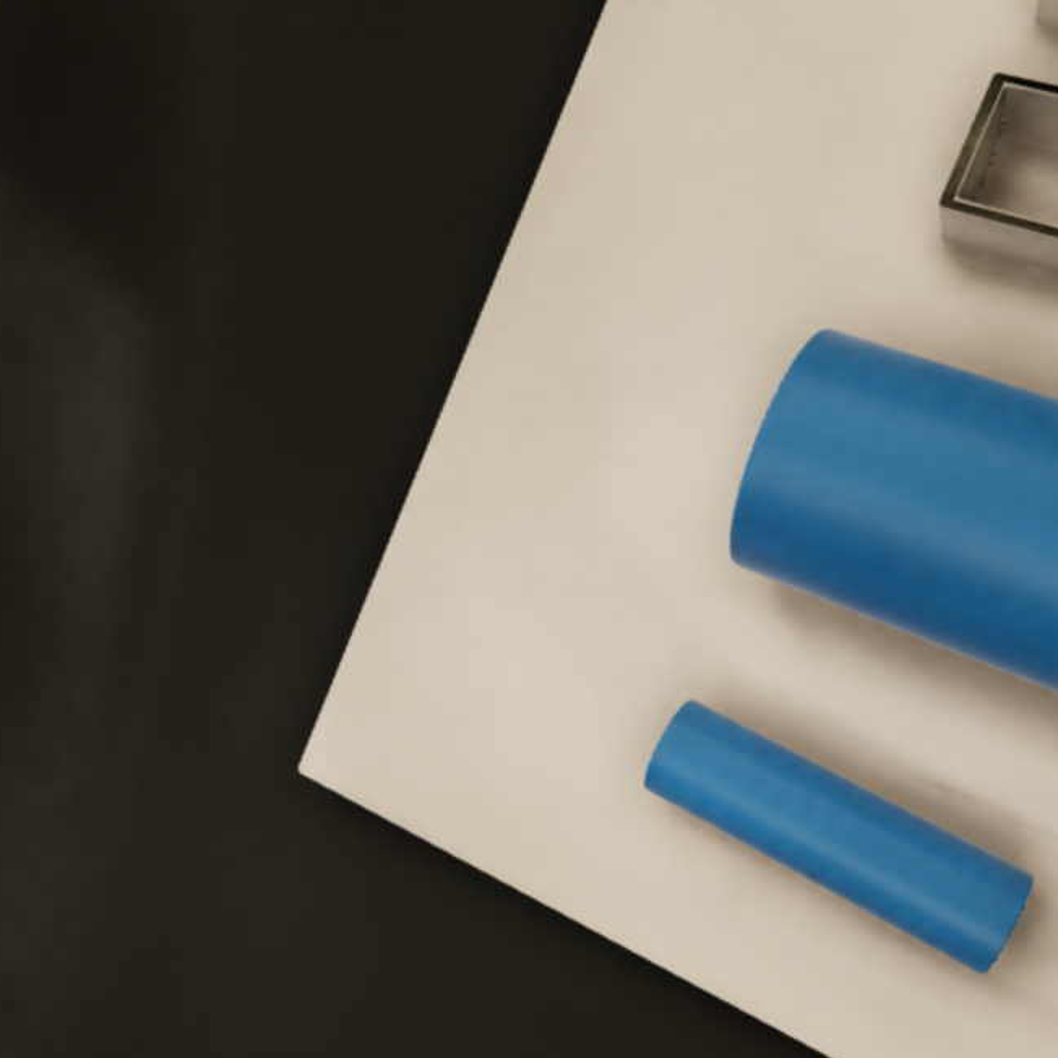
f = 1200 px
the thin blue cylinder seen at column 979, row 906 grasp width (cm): 1.4
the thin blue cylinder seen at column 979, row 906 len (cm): 4.9
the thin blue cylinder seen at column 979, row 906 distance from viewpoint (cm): 14.7
